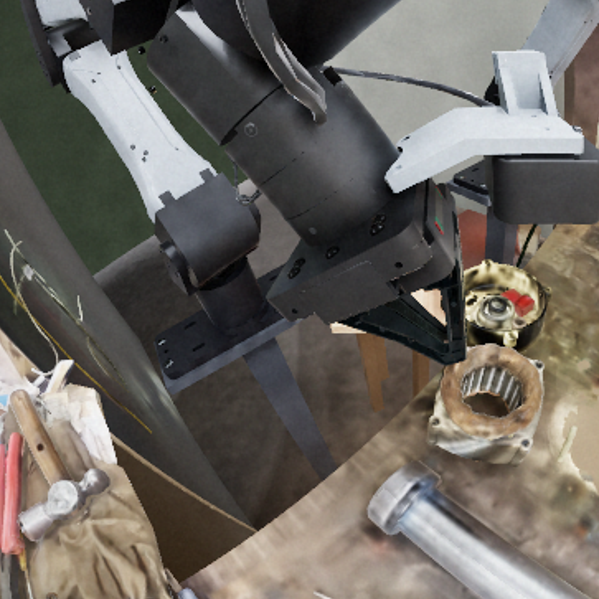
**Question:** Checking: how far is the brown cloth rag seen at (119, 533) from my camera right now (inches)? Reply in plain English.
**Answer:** In camera coordinates, the brown cloth rag seen at (119, 533) has a depth of 8.1 inches.

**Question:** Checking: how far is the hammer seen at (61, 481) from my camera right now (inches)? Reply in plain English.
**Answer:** In camera coordinates, the hammer seen at (61, 481) has a depth of 9.5 inches.

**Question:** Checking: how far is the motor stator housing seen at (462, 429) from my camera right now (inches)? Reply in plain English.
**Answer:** In camera coordinates, the motor stator housing seen at (462, 429) has a depth of 8.1 inches.

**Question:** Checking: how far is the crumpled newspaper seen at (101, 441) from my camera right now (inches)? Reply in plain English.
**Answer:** In camera coordinates, the crumpled newspaper seen at (101, 441) has a depth of 11.8 inches.

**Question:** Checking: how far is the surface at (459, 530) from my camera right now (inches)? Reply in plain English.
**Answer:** In camera coordinates, the surface at (459, 530) has a depth of 6.3 inches.

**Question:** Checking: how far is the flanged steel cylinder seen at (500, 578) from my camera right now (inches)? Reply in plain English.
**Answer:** In camera coordinates, the flanged steel cylinder seen at (500, 578) has a depth of 5.1 inches.

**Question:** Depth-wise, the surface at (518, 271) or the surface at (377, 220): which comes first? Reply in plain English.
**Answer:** The nearer to the camera, of the surface at (518, 271) and the surface at (377, 220), is the surface at (377, 220).

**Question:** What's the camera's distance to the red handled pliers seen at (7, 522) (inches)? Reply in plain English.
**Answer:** The depth of the red handled pliers seen at (7, 522) is 7.8 inches.

